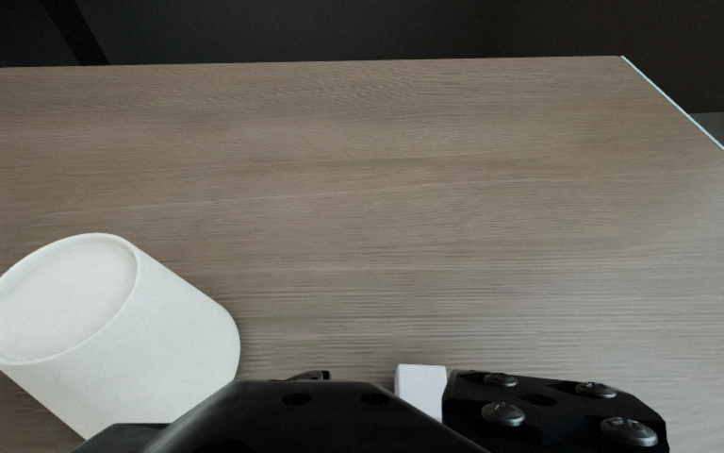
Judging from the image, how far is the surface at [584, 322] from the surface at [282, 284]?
6.2in
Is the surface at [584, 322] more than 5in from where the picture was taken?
Yes
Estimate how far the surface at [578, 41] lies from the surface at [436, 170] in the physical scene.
49.0in
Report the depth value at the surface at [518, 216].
8.8in
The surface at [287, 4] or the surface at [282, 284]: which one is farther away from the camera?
The surface at [287, 4]
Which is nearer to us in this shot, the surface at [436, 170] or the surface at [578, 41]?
The surface at [436, 170]
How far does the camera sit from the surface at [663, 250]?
8.1in
